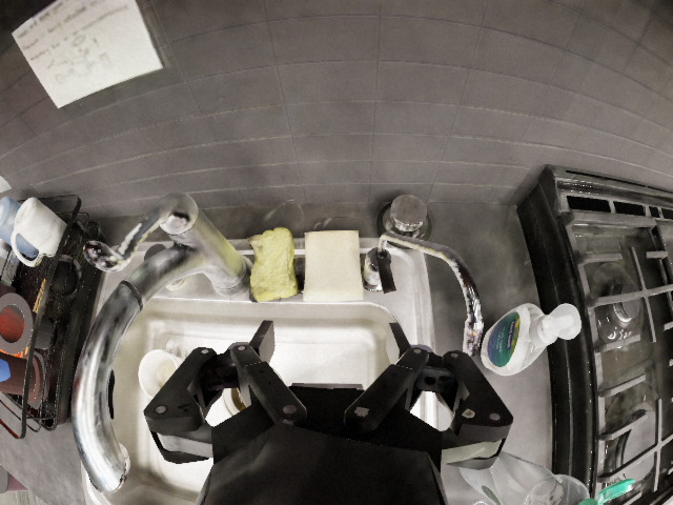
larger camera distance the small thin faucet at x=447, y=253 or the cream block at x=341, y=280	the cream block
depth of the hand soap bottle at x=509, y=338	287 mm
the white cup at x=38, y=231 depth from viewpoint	332 mm
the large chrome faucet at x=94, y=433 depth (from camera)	148 mm
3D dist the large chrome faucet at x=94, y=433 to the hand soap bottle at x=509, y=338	411 mm
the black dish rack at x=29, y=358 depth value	237 mm
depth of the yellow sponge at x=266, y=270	393 mm
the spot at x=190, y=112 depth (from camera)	287 mm
